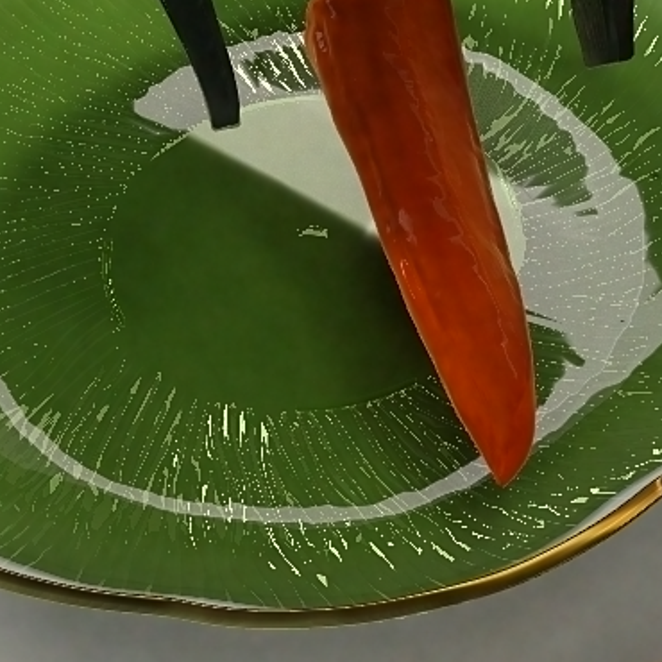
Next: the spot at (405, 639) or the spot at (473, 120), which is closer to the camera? the spot at (405, 639)
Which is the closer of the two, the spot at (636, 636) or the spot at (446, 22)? the spot at (636, 636)
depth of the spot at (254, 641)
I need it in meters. 0.265 m
